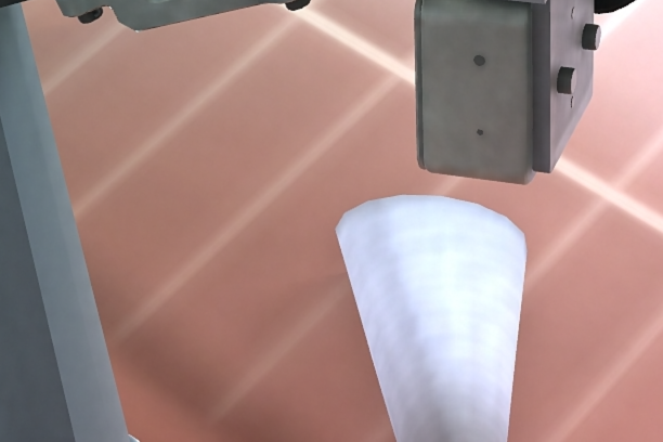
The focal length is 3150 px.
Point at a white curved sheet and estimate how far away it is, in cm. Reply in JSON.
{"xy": [410, 274], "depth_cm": 91.3}
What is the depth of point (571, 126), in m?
0.64
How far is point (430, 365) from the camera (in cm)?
89.0
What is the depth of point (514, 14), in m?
0.61
